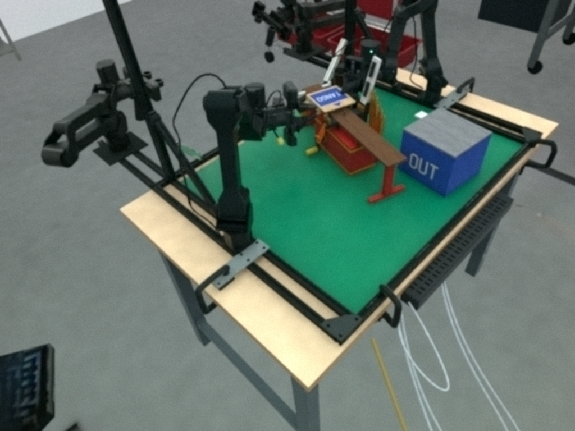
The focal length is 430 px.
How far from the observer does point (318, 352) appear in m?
0.921

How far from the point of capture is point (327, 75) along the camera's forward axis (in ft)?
5.455

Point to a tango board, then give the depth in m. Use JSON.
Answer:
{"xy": [333, 100], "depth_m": 1.312}

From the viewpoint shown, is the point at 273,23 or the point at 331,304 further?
the point at 273,23

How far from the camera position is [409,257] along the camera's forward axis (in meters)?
1.074

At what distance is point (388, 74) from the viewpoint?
141.2 centimetres

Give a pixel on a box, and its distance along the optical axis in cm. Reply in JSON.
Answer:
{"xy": [442, 161], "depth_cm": 115.2}

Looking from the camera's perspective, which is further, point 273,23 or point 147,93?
point 273,23

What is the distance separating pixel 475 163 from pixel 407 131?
21.4cm

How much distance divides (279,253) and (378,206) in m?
0.318

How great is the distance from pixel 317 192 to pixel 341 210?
0.101 m

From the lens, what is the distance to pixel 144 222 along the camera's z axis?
4.053ft

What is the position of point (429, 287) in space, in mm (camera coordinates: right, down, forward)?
(346, 175, 1038)

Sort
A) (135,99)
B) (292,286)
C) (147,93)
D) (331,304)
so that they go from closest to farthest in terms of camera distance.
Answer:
(331,304) → (292,286) → (147,93) → (135,99)

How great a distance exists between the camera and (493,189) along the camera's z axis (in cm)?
123.1

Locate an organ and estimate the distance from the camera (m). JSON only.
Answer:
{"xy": [351, 137], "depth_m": 1.247}

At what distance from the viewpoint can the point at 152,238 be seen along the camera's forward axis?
3.904ft

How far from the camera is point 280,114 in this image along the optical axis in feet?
3.988

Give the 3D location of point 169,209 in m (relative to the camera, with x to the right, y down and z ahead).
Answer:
(-0.350, -0.017, 1.266)

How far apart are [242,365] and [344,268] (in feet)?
2.371
